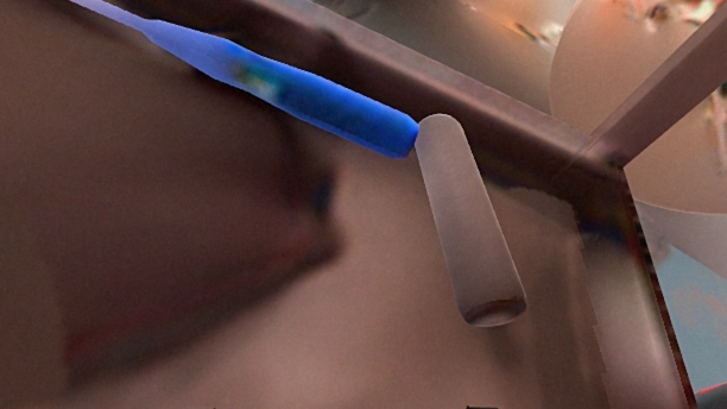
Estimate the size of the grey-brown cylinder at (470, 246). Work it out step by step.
True span: about 13.3 cm
Opposite edges: (423, 119), (500, 324)
Apparent span = sqrt((500 - 423)^2 + (324 - 119)^2) = 219 px
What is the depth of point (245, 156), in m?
0.252
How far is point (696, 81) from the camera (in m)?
0.257
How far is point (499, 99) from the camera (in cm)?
31.5
